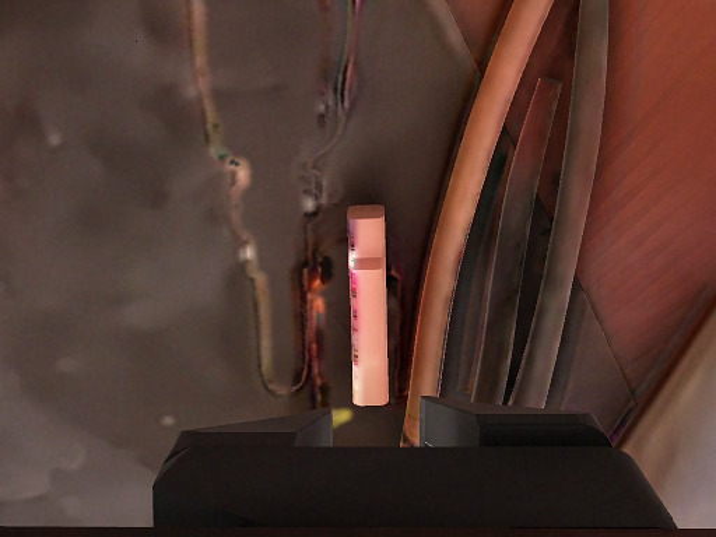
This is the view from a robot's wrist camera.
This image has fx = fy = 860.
When the small pink stick @ (372,341) and the dark curved strips @ (592,13) are compared by distance to the camera, the closer is the dark curved strips.
Comparing how far the point at (589,49) and the brown curved rod @ (428,354) are from the camera, the farther is the brown curved rod @ (428,354).
The estimated depth of the point at (139,428) from the camera is 28.3 cm.
Looking at the point at (141,292) and the point at (168,494), what sits nearer the lens is the point at (168,494).
The actual distance between the small pink stick @ (372,341) and the brown curved rod @ (428,354) is close to 2.1 cm.
The depth of the point at (281,13) is 22.0 cm.
The distance from the dark curved strips @ (592,13) to the point at (139,428) is 18.7 cm.
